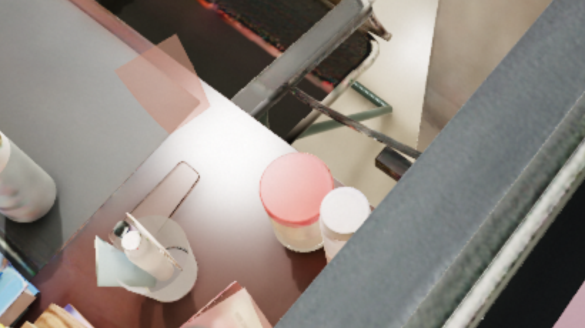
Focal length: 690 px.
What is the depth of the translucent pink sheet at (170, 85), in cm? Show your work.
True size ≈ 6.7 cm
Edge pixels: (140, 104), (195, 70)
Apparent size = √((195 - 140)² + (104 - 70)²) = 65 px
Distance from the camera = focal length × true size / apparent size = 690 × 6.7 / 65 = 71.1 cm
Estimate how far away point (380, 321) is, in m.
0.33
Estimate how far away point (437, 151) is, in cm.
36.4
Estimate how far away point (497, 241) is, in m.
0.32
